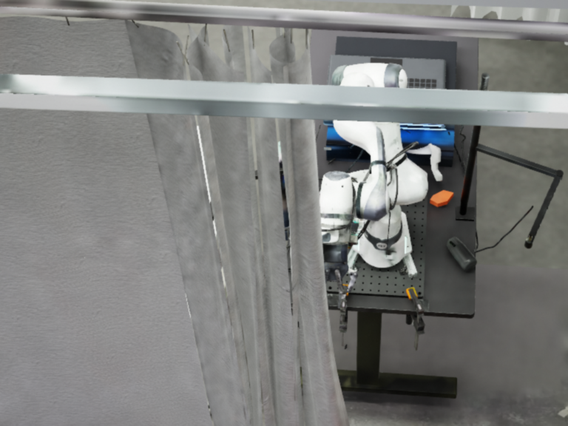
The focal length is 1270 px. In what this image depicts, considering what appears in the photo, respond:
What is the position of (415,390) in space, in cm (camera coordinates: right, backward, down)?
(47.1, -455.1, 63.5)

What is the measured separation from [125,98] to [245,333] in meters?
1.396

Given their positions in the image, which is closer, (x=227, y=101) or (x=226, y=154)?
(x=227, y=101)

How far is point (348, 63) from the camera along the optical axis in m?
4.348

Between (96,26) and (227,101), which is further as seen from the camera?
(96,26)

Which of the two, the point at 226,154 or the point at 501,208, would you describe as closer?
the point at 226,154

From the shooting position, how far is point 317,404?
12.065ft

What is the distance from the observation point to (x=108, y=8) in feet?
7.873

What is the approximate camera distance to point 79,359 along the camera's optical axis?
12.039 ft

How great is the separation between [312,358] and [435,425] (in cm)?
129.7

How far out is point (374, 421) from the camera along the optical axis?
4.596 m

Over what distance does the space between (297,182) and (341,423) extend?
4.163ft

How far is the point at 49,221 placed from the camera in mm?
3082

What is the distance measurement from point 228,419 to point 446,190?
3.477 ft

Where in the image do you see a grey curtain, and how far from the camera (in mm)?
(198,262), 3149 mm

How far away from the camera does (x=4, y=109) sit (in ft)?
8.916

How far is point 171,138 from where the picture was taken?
277.5 centimetres

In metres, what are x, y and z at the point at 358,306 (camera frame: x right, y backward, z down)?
(0.231, -3.944, 0.291)
